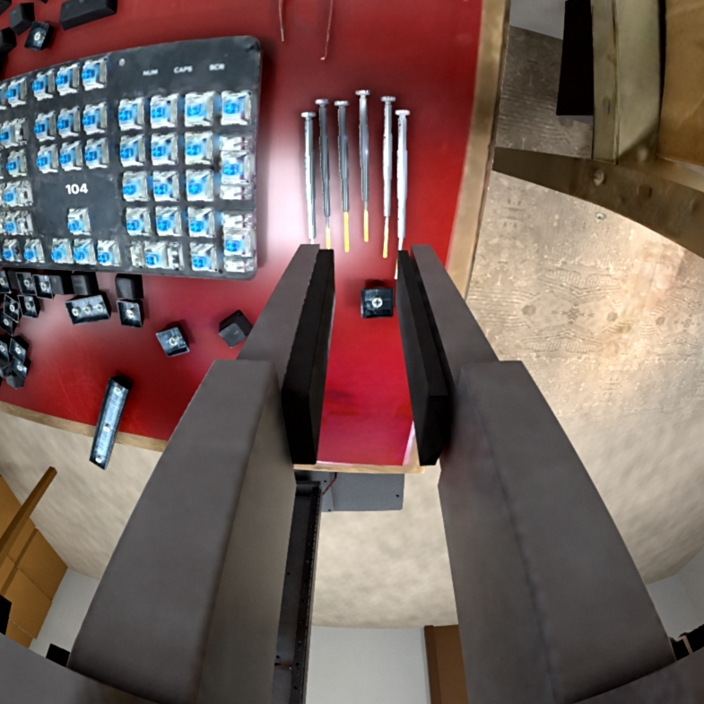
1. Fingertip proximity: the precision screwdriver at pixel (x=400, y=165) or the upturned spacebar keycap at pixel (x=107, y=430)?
precision screwdriver
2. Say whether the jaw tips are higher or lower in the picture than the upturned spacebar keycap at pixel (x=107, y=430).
higher
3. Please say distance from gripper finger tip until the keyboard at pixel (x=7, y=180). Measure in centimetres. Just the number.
25.4
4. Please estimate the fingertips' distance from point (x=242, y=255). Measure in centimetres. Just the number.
13.5
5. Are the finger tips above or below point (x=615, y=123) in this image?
below
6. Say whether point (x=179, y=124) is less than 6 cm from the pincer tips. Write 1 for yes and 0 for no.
0
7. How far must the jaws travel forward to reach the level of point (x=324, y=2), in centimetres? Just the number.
13.8
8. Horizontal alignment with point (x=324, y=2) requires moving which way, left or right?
left
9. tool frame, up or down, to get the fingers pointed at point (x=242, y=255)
down
